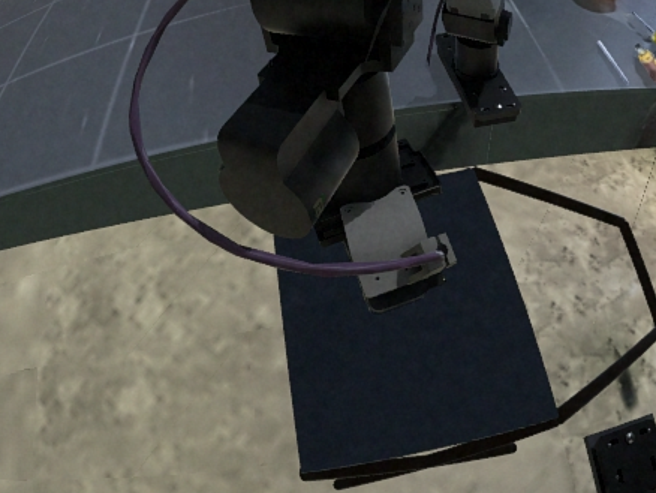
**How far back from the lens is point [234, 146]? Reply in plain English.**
The depth of point [234, 146] is 0.224 m.

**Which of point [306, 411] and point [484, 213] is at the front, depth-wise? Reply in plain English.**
Comparing point [306, 411] with point [484, 213], the nearer to the camera is point [306, 411].

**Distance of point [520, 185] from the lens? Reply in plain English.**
The depth of point [520, 185] is 0.521 m.

